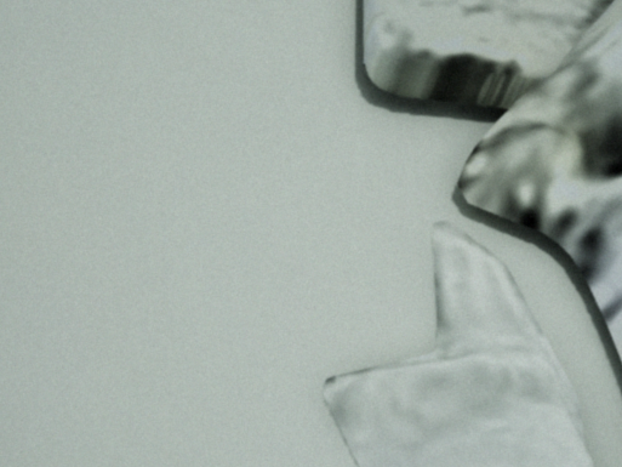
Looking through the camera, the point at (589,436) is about 206 millimetres away.
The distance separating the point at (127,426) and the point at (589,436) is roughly 83 millimetres.
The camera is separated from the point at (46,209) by 213 millimetres.
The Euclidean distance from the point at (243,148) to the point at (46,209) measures 42 millimetres.
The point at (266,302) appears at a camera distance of 210 millimetres.
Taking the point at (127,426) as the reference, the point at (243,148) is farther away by 43 millimetres.
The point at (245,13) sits 257 millimetres from the camera.
